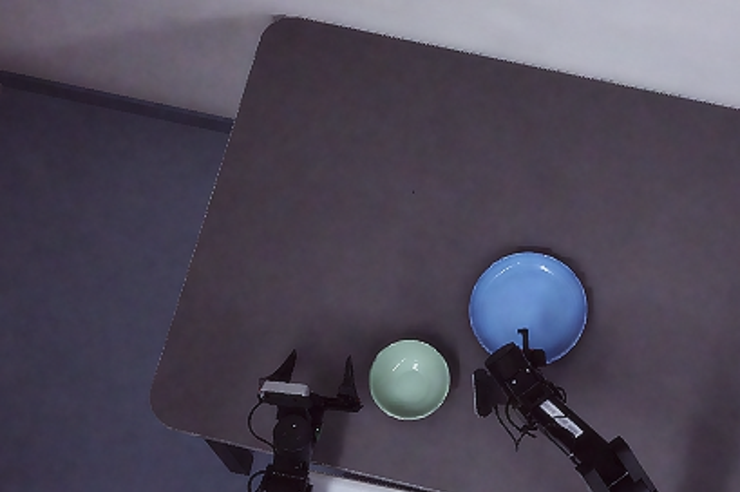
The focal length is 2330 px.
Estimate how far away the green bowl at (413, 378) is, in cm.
388.3
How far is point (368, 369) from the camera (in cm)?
390.7
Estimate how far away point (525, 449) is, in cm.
388.2
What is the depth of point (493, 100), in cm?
400.9
